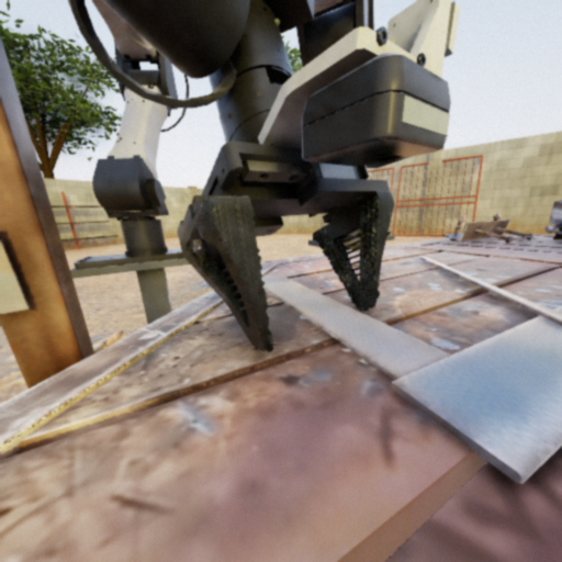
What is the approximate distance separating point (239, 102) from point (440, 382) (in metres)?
0.176

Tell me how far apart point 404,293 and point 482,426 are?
150mm

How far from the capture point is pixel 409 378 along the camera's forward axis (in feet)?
0.328

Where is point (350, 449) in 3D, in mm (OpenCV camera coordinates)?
(22, 54, 75)

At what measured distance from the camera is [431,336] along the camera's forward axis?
0.459ft

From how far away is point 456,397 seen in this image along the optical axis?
0.088 metres

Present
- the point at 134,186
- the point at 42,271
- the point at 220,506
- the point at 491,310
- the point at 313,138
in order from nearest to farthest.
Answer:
1. the point at 220,506
2. the point at 313,138
3. the point at 42,271
4. the point at 491,310
5. the point at 134,186

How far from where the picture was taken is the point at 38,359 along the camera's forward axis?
0.404ft

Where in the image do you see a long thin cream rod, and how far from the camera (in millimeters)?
(530, 304), 158 millimeters

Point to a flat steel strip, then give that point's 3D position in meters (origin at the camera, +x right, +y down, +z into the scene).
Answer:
(525, 415), at (0.082, 0.045, 0.080)

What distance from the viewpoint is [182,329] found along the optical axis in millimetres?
167

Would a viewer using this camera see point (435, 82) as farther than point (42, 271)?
No

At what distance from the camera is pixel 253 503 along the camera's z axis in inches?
2.46

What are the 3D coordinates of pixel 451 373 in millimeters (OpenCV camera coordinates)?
(73, 40, 101)

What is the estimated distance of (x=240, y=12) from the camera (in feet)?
0.380

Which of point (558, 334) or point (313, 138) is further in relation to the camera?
point (558, 334)

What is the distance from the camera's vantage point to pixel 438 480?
0.217 feet

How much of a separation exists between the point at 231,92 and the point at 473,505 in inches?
8.04

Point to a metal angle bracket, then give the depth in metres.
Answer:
(481, 228), 0.520 metres

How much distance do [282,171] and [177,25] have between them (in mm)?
76
